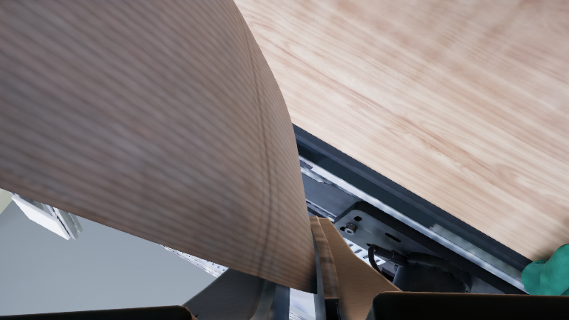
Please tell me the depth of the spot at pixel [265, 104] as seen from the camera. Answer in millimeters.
97 millimeters
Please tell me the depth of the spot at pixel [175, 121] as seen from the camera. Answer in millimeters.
66 millimeters
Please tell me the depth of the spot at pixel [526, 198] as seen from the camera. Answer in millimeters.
301 millimeters
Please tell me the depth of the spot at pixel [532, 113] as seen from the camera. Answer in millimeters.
242 millimeters
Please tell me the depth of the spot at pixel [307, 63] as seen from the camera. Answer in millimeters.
288 millimeters
